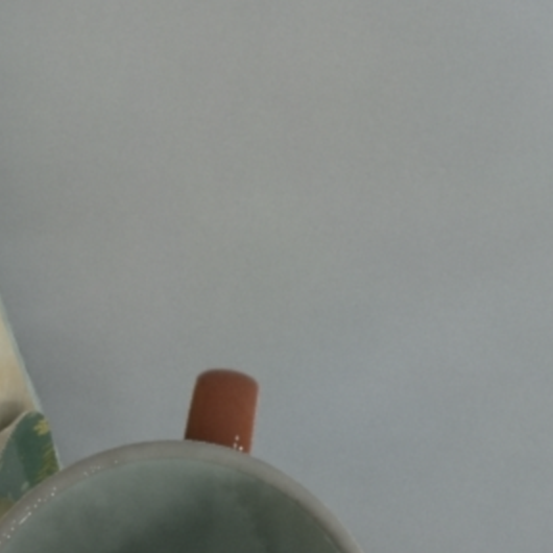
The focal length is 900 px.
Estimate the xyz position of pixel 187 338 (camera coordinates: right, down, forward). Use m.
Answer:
(-0.065, 0.045, 0.654)

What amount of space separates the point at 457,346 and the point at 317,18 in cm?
25.7

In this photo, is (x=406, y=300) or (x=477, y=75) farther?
(x=406, y=300)

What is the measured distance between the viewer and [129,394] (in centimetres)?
71.9

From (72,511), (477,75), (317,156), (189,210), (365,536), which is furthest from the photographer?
(365,536)

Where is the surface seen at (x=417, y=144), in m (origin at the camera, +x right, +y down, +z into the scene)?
(0.077, -0.072, 0.493)

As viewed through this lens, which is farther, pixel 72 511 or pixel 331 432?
pixel 331 432

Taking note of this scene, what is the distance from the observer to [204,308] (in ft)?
2.052

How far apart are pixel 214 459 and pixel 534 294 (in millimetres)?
440

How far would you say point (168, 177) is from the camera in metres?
0.542

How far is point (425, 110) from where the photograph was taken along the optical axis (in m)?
0.476

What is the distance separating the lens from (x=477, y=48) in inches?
17.50

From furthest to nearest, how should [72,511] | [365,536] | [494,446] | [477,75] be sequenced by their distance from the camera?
[365,536]
[494,446]
[477,75]
[72,511]

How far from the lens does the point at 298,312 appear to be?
2.003ft

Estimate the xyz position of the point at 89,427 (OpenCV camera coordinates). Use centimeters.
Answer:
(-15.9, 12.8, 76.6)

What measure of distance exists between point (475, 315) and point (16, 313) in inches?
13.08

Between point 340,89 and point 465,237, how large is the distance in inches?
4.87

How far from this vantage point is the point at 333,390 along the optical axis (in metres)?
0.667

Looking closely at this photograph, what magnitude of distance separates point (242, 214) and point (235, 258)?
40 mm

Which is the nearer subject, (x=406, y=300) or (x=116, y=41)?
(x=116, y=41)

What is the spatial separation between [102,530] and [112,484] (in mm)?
19

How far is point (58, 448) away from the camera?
0.801 m

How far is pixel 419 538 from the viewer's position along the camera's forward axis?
79.6cm
